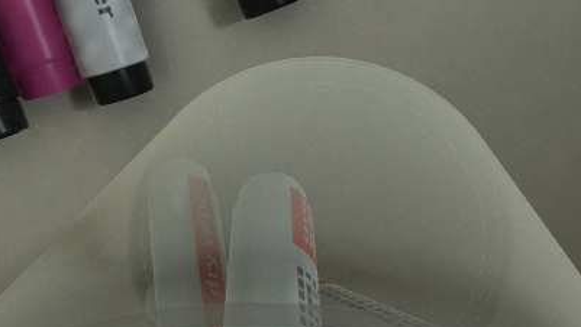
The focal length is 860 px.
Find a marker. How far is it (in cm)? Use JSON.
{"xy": [120, 74], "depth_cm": 20.0}
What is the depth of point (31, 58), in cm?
19.8
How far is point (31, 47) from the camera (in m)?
0.197
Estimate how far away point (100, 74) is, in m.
0.200
